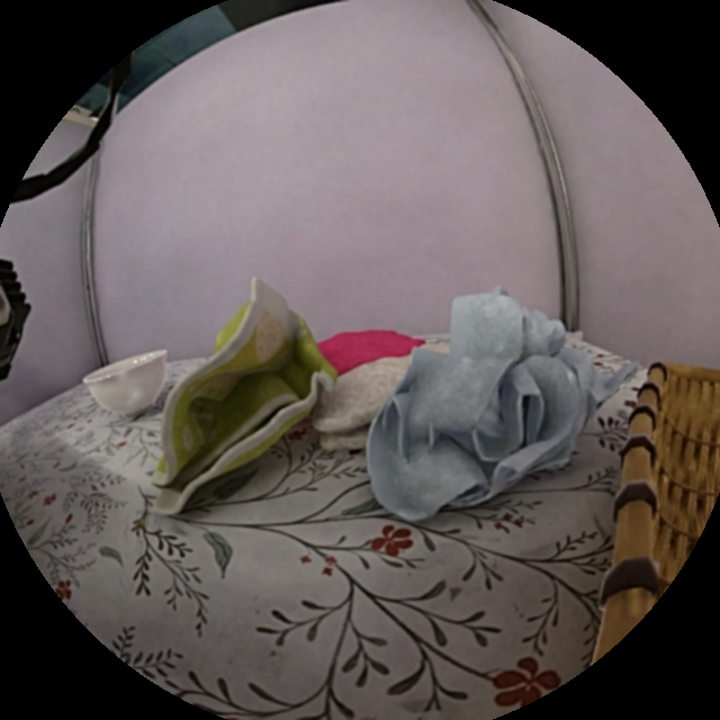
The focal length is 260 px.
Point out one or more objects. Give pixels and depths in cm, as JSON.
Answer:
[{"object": "light blue towel", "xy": [513, 385], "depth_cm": 9.8}, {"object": "white bowl", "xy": [118, 385], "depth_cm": 18.6}]

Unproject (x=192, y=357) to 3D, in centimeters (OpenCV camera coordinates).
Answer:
(-38.4, -0.6, 52.5)

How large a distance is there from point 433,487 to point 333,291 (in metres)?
0.40

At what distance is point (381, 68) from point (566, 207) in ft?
1.49

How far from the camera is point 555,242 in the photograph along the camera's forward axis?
36.9 cm

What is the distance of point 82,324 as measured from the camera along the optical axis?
1.554 feet

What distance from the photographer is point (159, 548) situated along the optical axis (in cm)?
7.5

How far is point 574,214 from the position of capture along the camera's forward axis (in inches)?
12.58

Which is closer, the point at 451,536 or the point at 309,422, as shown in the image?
the point at 451,536

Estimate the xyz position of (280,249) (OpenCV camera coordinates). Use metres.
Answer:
(-0.145, -0.202, 0.439)

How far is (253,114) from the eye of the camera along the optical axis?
352 mm

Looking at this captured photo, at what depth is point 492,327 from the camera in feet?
0.47

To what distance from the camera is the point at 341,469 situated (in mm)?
136

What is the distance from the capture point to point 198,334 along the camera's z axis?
1.662 feet

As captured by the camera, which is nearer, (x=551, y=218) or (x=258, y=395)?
(x=258, y=395)

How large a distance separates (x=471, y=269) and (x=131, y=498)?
51.6 cm

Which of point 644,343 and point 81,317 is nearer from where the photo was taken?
point 644,343

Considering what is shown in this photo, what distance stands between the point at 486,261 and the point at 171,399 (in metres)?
0.47
